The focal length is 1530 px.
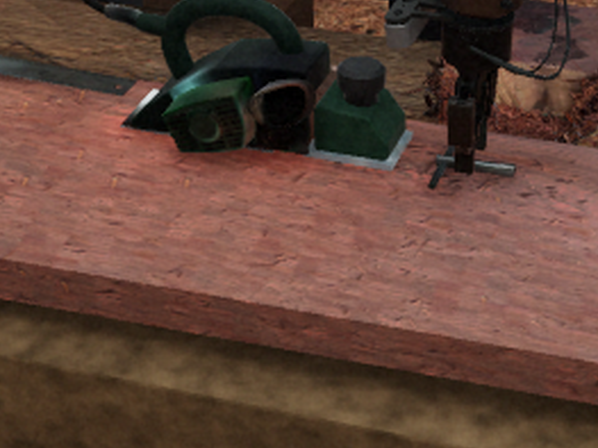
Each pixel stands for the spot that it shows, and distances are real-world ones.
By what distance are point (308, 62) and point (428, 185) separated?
19.2cm

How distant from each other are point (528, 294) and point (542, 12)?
690mm

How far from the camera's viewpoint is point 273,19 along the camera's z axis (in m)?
1.697

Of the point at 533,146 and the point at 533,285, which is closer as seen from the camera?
the point at 533,285

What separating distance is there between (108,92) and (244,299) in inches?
18.80

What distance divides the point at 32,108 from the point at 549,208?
0.630 metres

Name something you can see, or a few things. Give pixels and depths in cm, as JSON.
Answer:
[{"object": "green electric hand planer", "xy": [337, 126], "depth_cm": 169.7}]

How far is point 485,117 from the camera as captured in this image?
169.2 cm

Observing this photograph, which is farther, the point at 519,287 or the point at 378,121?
the point at 378,121

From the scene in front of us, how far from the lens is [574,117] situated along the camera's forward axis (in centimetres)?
193.5

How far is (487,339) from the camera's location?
1421mm

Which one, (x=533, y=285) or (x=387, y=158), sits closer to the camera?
(x=533, y=285)

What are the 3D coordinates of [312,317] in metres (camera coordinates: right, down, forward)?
(0.013, 0.089, 1.466)

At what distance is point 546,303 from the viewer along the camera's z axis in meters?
1.472

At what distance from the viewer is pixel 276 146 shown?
1714 millimetres

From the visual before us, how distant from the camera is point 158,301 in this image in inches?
59.84

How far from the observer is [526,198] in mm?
1646

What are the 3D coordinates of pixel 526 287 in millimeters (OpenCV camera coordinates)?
(224, 63, 1497)
